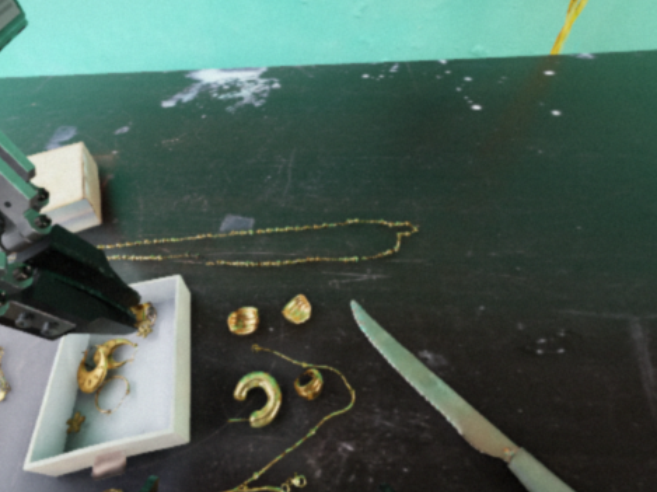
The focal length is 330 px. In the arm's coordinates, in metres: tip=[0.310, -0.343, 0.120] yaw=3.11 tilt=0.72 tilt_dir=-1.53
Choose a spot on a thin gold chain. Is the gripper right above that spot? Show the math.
Thin gold chain: at (296, 478)
Going straight down, the gripper lands at: (277, 491)
Offset right in the picture ≈ 0.008 m
Offset up in the picture ≈ 0.004 m
Picture right, in the arm's axes = (cos(yaw), sin(yaw)) = (cos(3.11), sin(3.11)) = (-1.000, 0.032)
Picture up, in the arm's axes = (-sin(yaw), cos(yaw)) = (-0.032, -1.000)
Move = offset right · picture right + offset up · picture up = 0.008 · (-1.000, 0.032) + 0.004 · (-0.032, -1.000) = (-0.008, -0.004) m
New position = tip + move = (0.310, -0.343) + (-0.008, -0.004) = (0.302, -0.347) m
Distance to move = √((-0.008)² + (-0.004)²) = 0.009 m
Lined up (within 0.02 m)? 0.009 < 0.02, so yes
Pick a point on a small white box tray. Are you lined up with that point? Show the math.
Small white box tray: at (167, 377)
Going straight down, the gripper lands at: (277, 491)
Offset right in the picture ≈ -0.064 m
Offset up in the picture ≈ 0.048 m
Picture right, in the arm's axes = (cos(yaw), sin(yaw)) = (cos(3.11), sin(3.11)) = (-1.000, 0.032)
Picture up, in the arm's axes = (-sin(yaw), cos(yaw)) = (-0.032, -1.000)
Move = offset right · picture right + offset up · picture up = -0.064 · (-1.000, 0.032) + 0.048 · (-0.032, -1.000) = (0.062, -0.050) m
New position = tip + move = (0.310, -0.343) + (0.062, -0.050) = (0.372, -0.393) m
Distance to move = √(0.062² + (-0.050)²) = 0.080 m
Lined up (within 0.02 m)? 0.080 ≥ 0.02, so no
